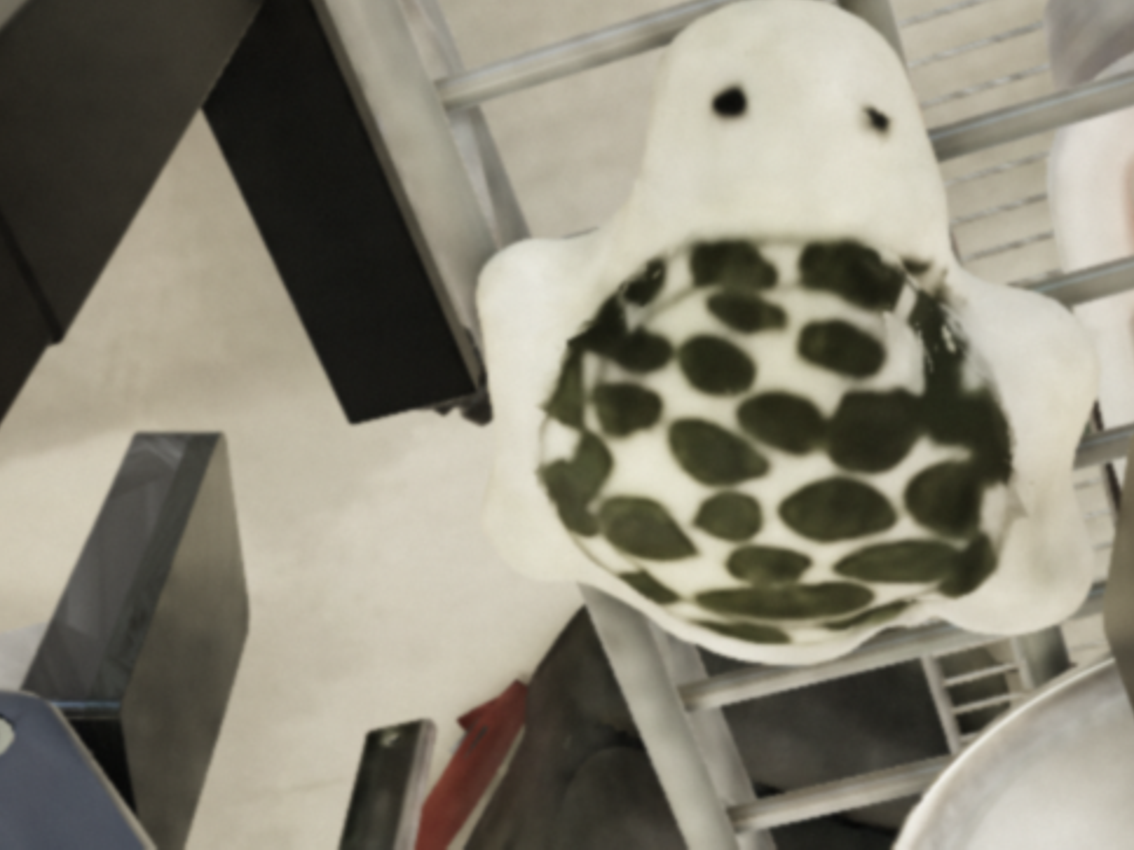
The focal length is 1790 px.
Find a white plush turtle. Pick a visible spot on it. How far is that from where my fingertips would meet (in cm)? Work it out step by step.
Where the fingertips would meet: at (673, 461), depth: about 16.9 cm
White plush turtle: at (917, 471), depth: about 16.2 cm
Ahead = object depth - fingertip depth = 16.2 - 16.9 = -0.7 cm
Right of the fingertips: about 2.2 cm
Down from the fingertips: about 0.0 cm
Distance = sqrt(ahead^2 + right^2 + down^2) = sqrt((-0.7)^2 + 2.2^2 + 0.0^2) = 2.3 cm
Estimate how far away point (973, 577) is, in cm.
16.9
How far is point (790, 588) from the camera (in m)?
0.17
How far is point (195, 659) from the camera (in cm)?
14.3
